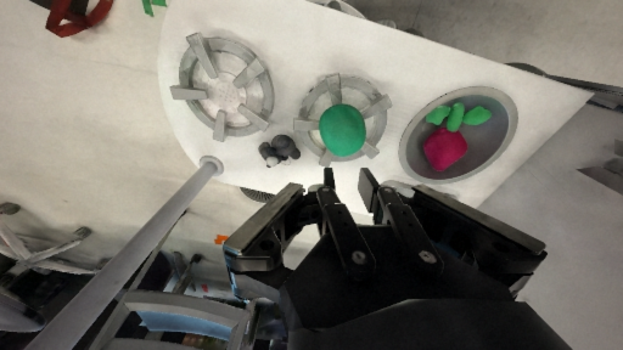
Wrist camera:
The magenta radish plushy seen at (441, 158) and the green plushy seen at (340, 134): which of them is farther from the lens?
magenta radish plushy

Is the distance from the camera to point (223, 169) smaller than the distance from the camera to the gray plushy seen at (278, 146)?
No.

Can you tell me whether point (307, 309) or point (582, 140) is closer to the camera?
point (307, 309)

